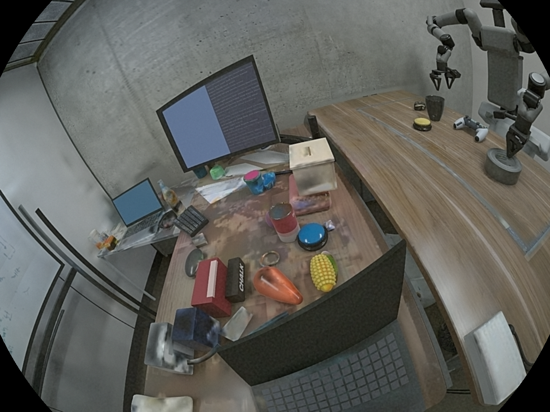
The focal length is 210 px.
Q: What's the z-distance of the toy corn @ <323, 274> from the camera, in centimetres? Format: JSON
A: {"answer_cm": 43.0}
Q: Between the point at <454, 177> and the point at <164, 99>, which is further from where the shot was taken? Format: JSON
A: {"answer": "point at <164, 99>"}
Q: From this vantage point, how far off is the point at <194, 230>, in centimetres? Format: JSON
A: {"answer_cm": 76.4}
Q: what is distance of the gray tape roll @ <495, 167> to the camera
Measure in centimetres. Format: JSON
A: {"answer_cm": 35.5}
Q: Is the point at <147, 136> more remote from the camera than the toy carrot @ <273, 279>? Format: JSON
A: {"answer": true}
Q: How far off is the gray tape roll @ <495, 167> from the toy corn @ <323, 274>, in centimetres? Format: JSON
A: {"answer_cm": 60.0}
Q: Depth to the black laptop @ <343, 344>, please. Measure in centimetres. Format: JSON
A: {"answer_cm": 30.7}
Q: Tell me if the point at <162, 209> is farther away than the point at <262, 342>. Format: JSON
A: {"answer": true}
